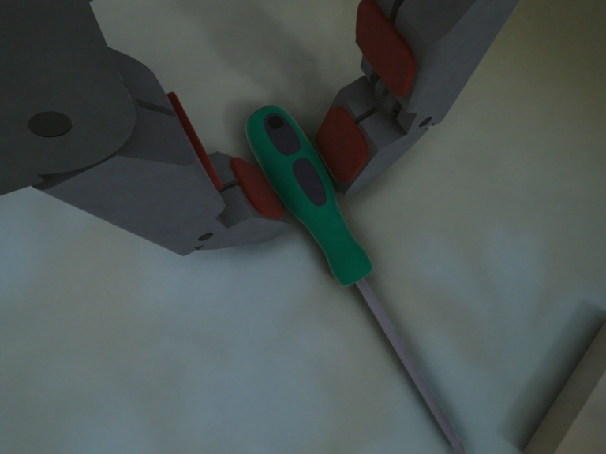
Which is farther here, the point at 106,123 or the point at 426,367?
the point at 426,367

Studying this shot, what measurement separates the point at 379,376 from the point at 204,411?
0.091 meters

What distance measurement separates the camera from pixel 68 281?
0.187 meters

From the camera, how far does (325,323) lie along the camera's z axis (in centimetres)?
18.2

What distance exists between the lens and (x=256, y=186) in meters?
0.157

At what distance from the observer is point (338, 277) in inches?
6.75

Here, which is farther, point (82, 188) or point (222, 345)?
point (222, 345)

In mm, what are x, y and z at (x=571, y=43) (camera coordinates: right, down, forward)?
(161, -110, 207)

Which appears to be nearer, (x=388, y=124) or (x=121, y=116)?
(x=121, y=116)

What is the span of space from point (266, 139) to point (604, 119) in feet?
0.638

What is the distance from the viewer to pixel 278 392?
177 millimetres

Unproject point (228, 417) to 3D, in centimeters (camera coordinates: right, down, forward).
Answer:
(-3.8, 9.6, 17.5)

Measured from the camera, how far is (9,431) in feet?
0.574

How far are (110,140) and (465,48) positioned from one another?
0.325 feet

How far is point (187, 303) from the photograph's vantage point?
0.185m

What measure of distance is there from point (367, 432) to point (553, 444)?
0.084 m

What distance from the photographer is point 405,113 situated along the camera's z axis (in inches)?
5.29

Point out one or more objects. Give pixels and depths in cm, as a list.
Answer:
- green screwdriver (323, 222): 17.0 cm
